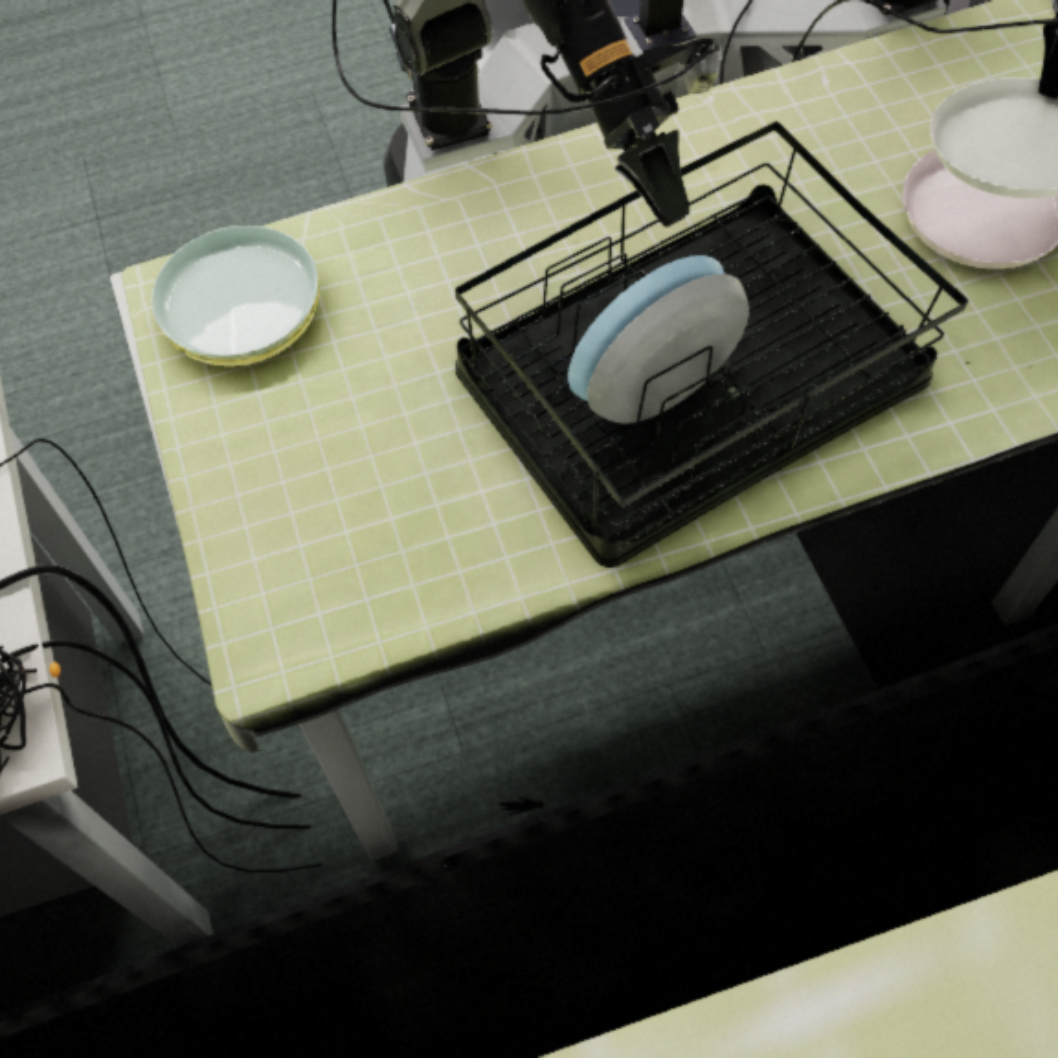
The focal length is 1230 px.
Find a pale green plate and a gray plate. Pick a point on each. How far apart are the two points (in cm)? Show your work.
Pale green plate: at (243, 276), depth ≈ 138.0 cm
Gray plate: at (618, 375), depth ≈ 112.3 cm
Difference in the image plane ≈ 41.6 cm
Depth difference = 138.0 − 112.3 = 25.7 cm
Total distance = √(difference in the image plane² + depth difference²) = √(41.6² + 25.7²) = 48.9 cm
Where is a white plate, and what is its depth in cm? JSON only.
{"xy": [1009, 158], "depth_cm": 126.9}
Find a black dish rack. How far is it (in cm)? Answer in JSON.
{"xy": [469, 285], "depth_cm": 121.2}
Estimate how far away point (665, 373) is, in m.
1.17
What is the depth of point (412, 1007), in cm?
171.1
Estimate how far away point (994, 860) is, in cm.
176.2
